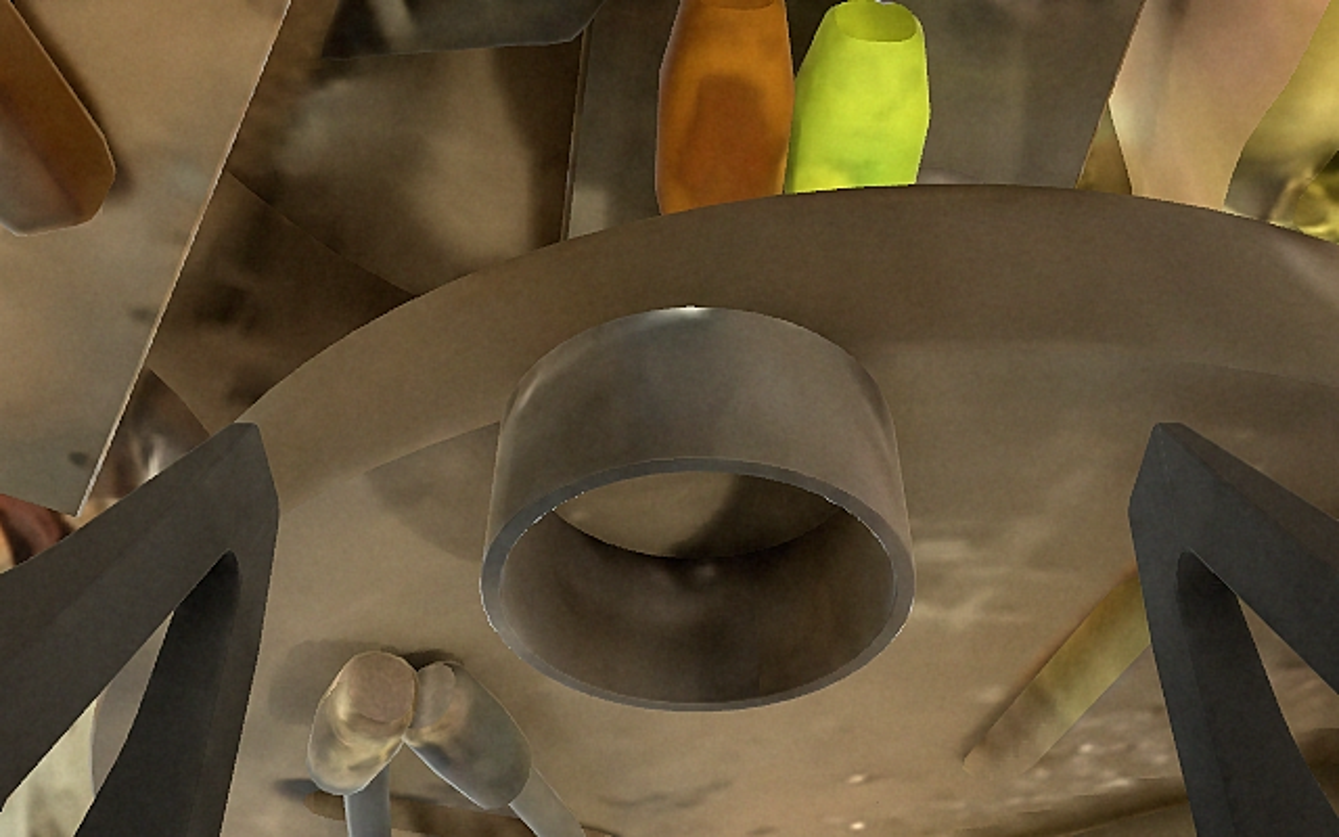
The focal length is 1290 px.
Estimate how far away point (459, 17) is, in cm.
68.6
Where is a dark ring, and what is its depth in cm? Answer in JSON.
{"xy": [678, 392], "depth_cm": 16.8}
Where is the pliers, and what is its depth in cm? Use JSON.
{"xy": [434, 702], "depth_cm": 23.6}
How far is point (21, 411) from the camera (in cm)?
59.2
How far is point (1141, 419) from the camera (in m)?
0.196
